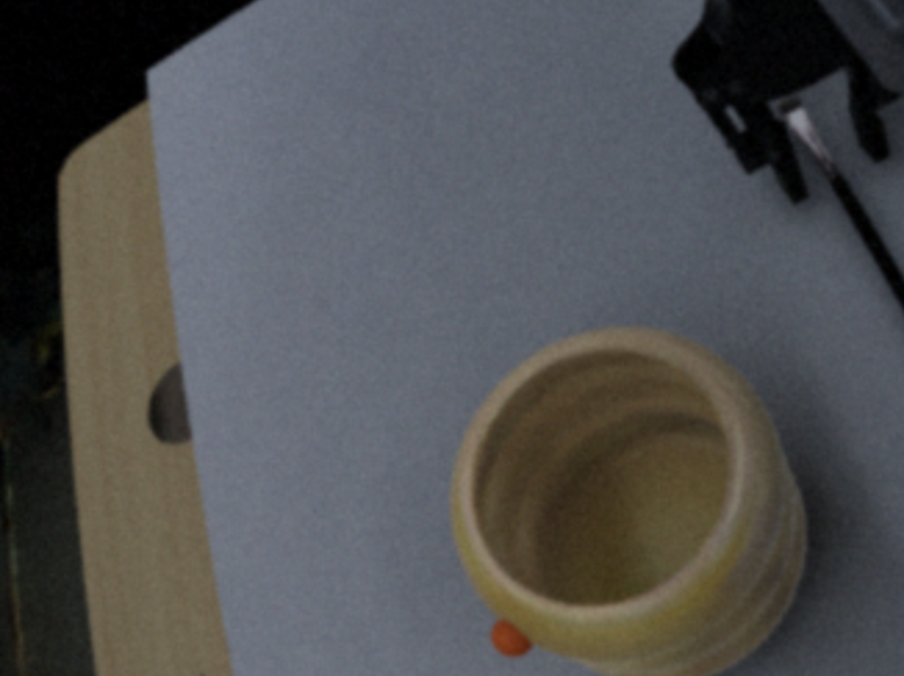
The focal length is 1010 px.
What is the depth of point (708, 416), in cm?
34.3
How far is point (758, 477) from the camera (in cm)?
26.7
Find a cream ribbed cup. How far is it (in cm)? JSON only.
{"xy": [555, 511], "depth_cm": 38.6}
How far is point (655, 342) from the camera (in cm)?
29.4
